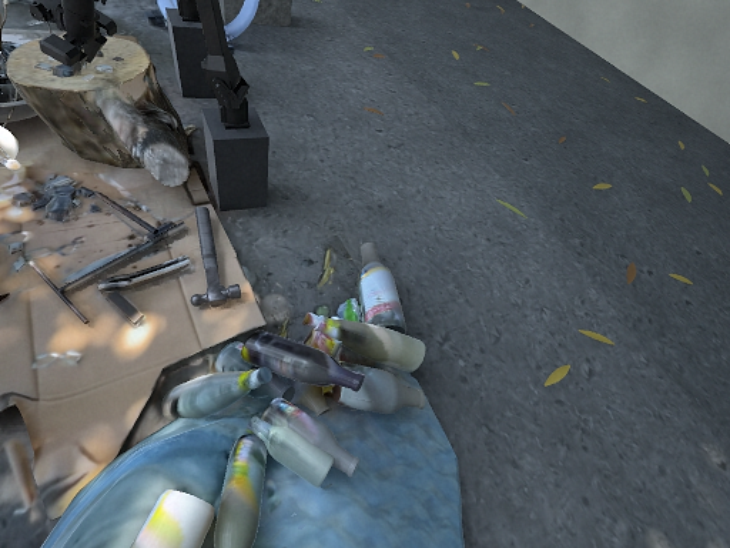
Operator: Camera-to-dark grey hammer at (201,214) range? Answer in inches.
Robot: Approx. 39.3 in
Operator: Estimate the distance that separates the empty bottles at (385,396) and the spot at (23,397). Answer in inches.
Robot: Approx. 26.1 in
Operator: Distance of the brown cardboard sheet at (42,376) from the lens? Answer in inches.
Robot: Approx. 27.7 in
Operator: how far apart the bottle at (235,498) and the wooden log at (123,126)
Answer in inches.
Robot: Approx. 36.0 in
Operator: Next: the blue-grey angular fragment at (60,209) or the empty bottles at (385,396), which is closer to the camera?
Robot: The empty bottles
